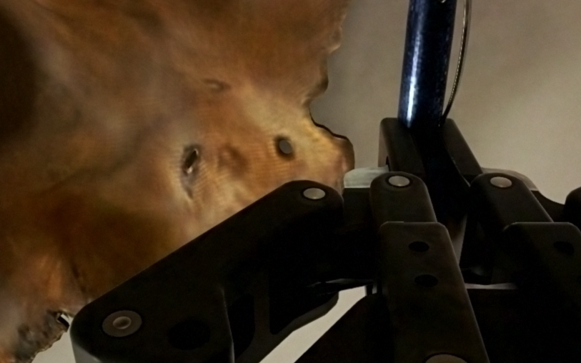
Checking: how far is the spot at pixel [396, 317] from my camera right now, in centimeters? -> 8.1 centimeters
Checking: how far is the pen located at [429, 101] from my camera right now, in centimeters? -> 15.1 centimeters
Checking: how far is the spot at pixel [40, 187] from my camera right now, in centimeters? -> 26.5 centimeters
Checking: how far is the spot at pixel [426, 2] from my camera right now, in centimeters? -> 14.0 centimeters
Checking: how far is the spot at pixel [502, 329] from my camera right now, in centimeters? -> 8.7 centimeters
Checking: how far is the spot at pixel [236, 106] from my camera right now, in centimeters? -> 22.9 centimeters
